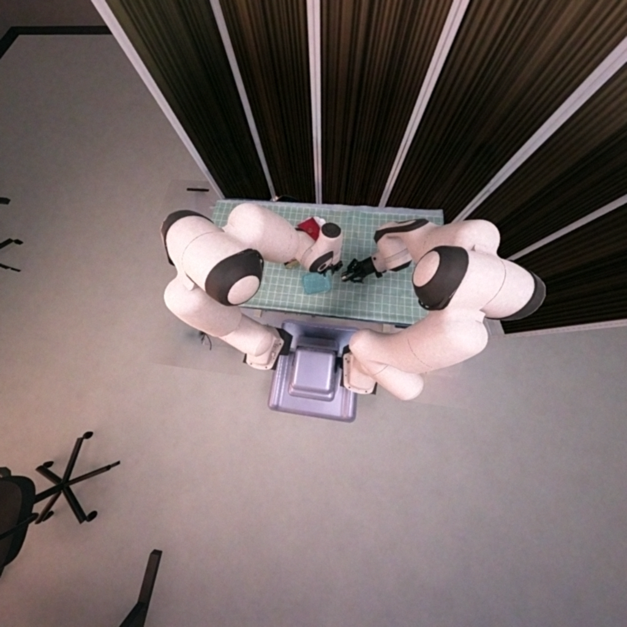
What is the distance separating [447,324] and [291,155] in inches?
61.89

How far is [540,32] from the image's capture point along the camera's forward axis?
1.932ft

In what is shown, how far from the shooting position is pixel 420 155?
3.395 ft

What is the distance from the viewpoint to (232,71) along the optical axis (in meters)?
1.022

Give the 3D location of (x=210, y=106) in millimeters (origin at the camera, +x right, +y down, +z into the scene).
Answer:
(-549, -1100, 980)

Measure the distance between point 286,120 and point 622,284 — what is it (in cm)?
186.9

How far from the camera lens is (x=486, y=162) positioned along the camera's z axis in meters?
0.907

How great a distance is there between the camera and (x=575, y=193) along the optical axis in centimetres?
83.2

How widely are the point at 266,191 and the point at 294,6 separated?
1.054 m

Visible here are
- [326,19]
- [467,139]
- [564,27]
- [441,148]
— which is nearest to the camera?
[564,27]

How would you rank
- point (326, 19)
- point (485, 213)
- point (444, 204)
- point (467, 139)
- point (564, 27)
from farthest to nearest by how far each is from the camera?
point (444, 204) > point (485, 213) > point (467, 139) > point (326, 19) > point (564, 27)

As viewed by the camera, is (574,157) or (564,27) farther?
(574,157)

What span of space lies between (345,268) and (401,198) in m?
0.759

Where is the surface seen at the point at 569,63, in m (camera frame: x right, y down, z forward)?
(0.838, -0.816, 0.602)

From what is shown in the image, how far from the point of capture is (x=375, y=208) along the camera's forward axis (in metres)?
1.130

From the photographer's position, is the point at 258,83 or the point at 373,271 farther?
the point at 258,83

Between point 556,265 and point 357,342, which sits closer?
point 357,342

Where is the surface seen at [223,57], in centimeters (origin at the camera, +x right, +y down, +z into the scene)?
(-46.3, -132.3, 95.1)

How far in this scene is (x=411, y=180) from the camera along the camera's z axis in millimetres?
1170

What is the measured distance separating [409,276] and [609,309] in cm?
87.1

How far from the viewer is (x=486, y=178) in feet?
3.130

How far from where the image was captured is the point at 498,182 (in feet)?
3.027

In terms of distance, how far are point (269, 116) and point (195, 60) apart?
1.351ft
